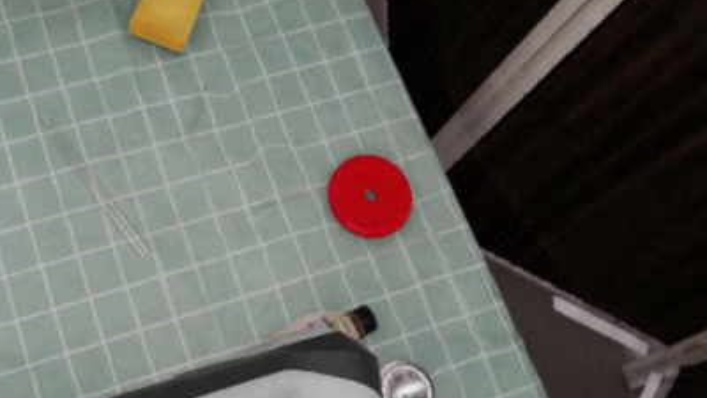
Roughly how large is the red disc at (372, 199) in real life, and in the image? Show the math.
Real size ≈ 9.7 cm
Edges: (339, 166), (400, 227)
Apparent size = sqrt((400 - 339)^2 + (227 - 166)^2) = 86 px
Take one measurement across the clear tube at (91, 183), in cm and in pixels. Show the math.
Real size ≈ 19.1 cm
Edges: (40, 115), (145, 254)
Apparent size = sqrt((145 - 40)^2 + (254 - 115)^2) = 174 px
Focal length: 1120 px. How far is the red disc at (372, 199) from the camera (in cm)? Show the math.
Depth = focal length * real size / apparent size = 1120 * 9.7 / 86 = 126.3 cm
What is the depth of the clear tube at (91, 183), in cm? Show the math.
Depth = focal length * real size / apparent size = 1120 * 19.1 / 174 = 122.9 cm
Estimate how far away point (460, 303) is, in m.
1.242
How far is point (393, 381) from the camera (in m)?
1.081
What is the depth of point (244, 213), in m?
1.234
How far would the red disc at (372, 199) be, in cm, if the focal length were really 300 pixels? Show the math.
Depth = focal length * real size / apparent size = 300 * 9.7 / 86 = 33.8 cm
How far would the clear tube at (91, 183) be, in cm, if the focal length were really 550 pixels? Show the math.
Depth = focal length * real size / apparent size = 550 * 19.1 / 174 = 60.4 cm
